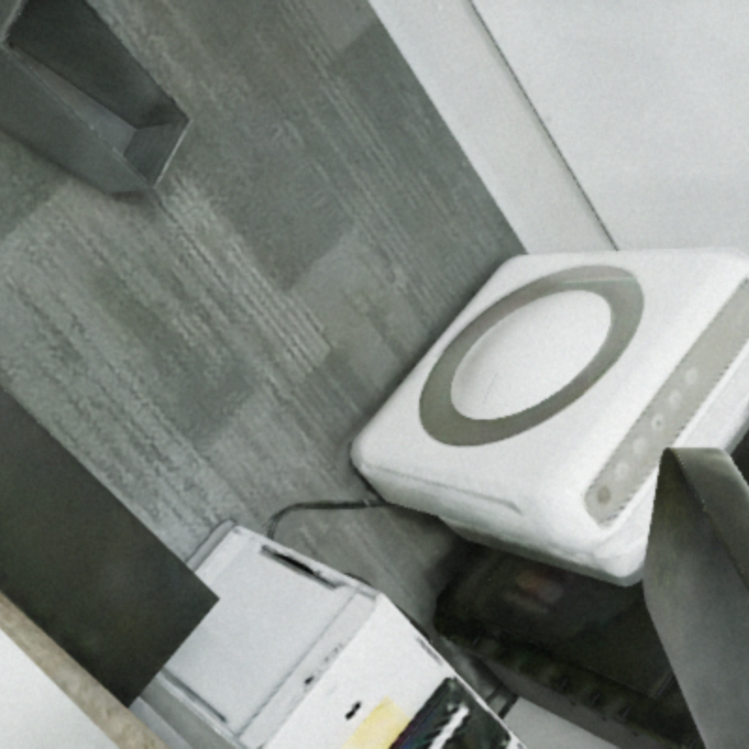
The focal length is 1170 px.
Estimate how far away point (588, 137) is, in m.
1.72
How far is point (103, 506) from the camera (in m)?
0.97
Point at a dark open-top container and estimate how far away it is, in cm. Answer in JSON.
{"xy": [88, 87], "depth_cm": 138.4}
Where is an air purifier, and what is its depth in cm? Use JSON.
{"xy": [499, 452], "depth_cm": 138.2}
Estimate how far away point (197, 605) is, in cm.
102.2
